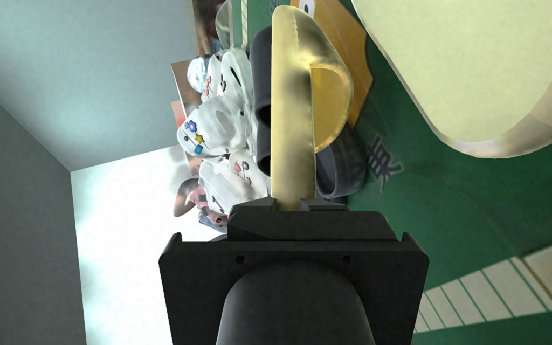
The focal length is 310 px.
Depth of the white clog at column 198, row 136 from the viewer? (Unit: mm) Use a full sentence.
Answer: From where the picture was taken, the white clog at column 198, row 136 is about 727 millimeters away.
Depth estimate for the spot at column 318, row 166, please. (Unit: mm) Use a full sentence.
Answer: The estimated depth of the spot at column 318, row 166 from the camera is 459 millimeters.
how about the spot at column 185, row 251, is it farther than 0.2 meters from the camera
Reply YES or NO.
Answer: NO
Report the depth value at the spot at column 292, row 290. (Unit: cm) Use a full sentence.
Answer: The spot at column 292, row 290 sits 10.1 centimeters from the camera.
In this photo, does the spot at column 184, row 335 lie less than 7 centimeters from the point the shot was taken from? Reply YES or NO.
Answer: NO
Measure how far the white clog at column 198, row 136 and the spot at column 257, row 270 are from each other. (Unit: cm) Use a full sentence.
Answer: The 3D distance between the white clog at column 198, row 136 and the spot at column 257, row 270 comes to 64.7 centimeters.
